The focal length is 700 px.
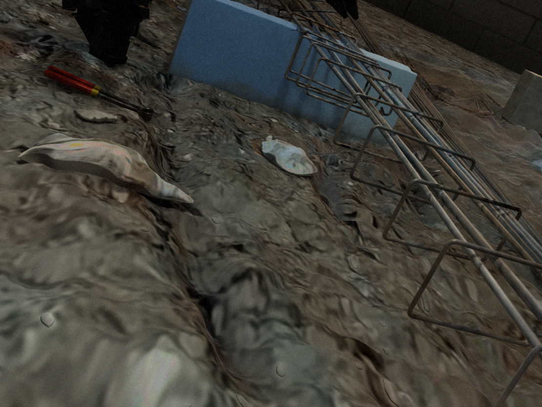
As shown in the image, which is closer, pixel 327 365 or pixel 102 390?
pixel 102 390

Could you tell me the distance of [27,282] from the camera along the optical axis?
2.589ft

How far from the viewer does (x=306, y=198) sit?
1.30m

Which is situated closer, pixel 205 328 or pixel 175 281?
pixel 205 328

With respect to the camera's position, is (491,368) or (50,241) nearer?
(50,241)

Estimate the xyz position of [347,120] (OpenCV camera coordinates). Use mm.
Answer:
(201, -217, 1836)

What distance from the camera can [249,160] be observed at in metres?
1.37

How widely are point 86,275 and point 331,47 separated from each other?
954 millimetres

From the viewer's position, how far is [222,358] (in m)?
0.80

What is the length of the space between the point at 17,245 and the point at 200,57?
38.55 inches

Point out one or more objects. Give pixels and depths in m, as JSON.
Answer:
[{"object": "small beige stone", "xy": [98, 115], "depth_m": 1.245}, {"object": "big white rock", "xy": [278, 151], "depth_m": 1.416}]

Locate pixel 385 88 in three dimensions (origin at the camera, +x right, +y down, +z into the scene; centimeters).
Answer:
(23.7, -23.6, 144.9)

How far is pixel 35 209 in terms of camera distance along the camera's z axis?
0.91 meters

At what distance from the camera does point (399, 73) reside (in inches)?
70.83

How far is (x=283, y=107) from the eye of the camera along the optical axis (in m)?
1.80

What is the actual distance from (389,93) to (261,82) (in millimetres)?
438

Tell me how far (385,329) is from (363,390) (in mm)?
190

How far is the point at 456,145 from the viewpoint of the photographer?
2099mm
